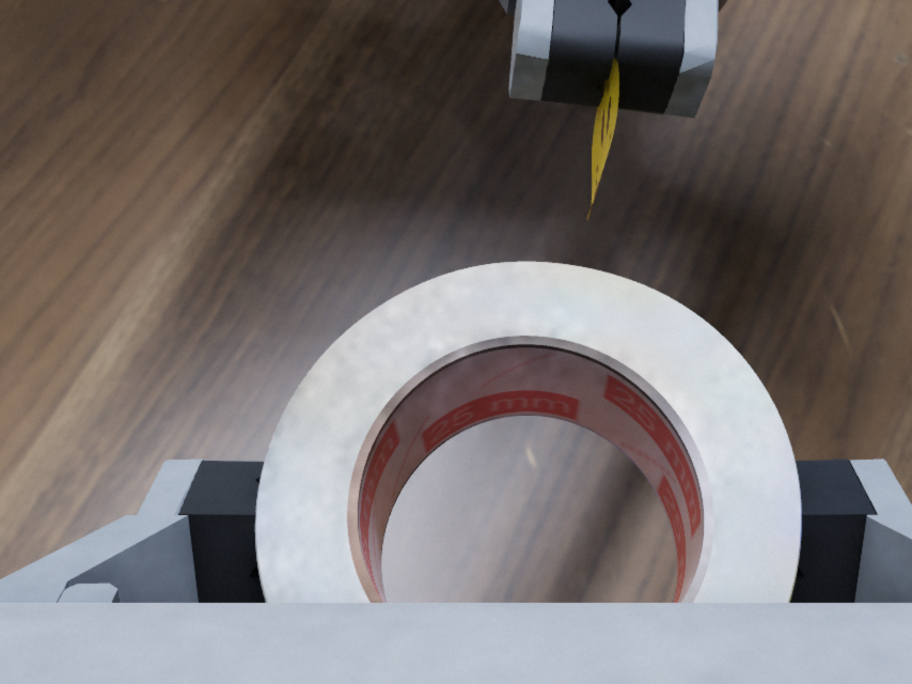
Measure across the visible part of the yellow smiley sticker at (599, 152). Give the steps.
Actual size: about 2.4 cm
Edges: (587, 222), (616, 59)
Size in pixels = sqrt((616 - 587)^2 + (222 - 59)^2) = 166 px
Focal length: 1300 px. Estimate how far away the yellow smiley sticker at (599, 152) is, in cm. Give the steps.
Distance from the camera = focal length * actual size / size in pixels = 1300 * 2.4 / 166 = 18.8 cm
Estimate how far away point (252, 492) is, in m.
0.163
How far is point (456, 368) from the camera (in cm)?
16.7
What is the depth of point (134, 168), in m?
0.365
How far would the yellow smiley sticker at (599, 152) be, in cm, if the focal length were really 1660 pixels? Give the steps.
Distance from the camera = focal length * actual size / size in pixels = 1660 * 2.4 / 166 = 24.0 cm
